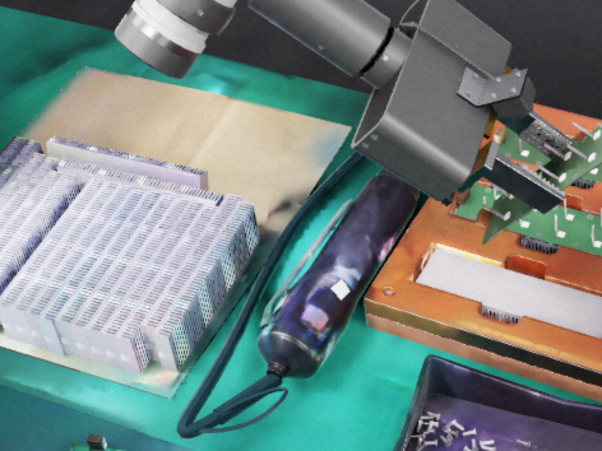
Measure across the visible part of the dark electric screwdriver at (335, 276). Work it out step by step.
Real span ≈ 5.9 cm
Endpoints: (303, 256), (362, 294)
Span in the image = sqrt((362 - 303)^2 + (294 - 256)^2) = 70 px
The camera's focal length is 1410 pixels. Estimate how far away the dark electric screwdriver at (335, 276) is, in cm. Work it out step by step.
Depth = focal length * real span / span in the image = 1410 * 5.9 / 70 = 118.8 cm
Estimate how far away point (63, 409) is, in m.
1.153
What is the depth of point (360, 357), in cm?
116.9
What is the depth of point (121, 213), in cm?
124.5
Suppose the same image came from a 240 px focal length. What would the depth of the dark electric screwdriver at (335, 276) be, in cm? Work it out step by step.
Depth = focal length * real span / span in the image = 240 * 5.9 / 70 = 20.2 cm
